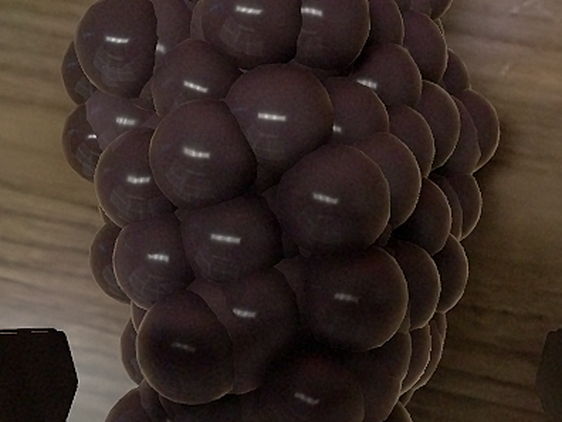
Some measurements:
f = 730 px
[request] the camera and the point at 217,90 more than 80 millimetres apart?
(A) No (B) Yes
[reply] (B)
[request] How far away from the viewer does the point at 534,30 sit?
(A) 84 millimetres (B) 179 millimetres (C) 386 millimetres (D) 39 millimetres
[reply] (B)
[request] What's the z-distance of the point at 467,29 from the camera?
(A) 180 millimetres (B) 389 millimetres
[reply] (A)
